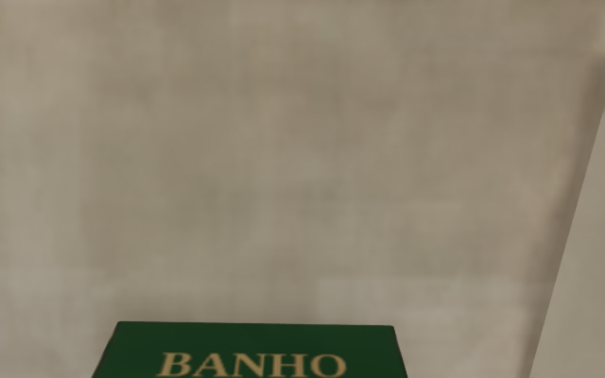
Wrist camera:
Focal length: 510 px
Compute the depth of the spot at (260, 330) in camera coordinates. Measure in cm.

9.3cm

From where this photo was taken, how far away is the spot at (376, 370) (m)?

0.085m

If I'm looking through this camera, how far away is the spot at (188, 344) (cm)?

8.9cm

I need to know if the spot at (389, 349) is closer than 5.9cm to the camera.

no

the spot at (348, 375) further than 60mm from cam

yes

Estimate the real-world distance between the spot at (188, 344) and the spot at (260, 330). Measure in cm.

1.3cm

